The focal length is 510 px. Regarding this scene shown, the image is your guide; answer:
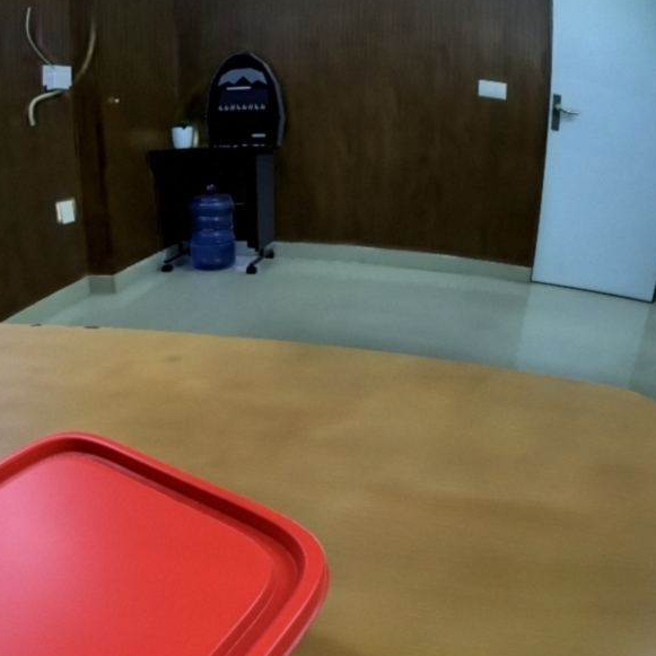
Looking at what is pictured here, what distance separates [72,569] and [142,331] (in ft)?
1.18

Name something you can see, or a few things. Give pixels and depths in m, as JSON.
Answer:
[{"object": "red lid", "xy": [32, 553], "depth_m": 0.138}]

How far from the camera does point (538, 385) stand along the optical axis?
0.39 m

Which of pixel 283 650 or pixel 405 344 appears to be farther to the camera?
pixel 405 344

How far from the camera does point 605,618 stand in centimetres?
17.6

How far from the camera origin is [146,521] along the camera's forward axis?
160 millimetres

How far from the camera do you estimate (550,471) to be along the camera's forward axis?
28.1 cm

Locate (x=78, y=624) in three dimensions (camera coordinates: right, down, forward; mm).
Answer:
(-71, 82, 115)

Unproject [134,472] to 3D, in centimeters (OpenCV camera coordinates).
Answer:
(-7.9, 5.8, 19.2)

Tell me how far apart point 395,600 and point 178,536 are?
0.319 feet

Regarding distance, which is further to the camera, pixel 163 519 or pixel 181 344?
pixel 181 344

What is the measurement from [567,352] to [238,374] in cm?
162.5

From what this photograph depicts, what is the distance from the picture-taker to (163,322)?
1.81 metres

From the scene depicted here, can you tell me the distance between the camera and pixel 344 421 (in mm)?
326

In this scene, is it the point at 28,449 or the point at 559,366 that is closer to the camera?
the point at 28,449

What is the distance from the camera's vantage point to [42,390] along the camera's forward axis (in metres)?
0.35

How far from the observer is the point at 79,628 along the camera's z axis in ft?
0.37

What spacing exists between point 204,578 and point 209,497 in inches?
1.57
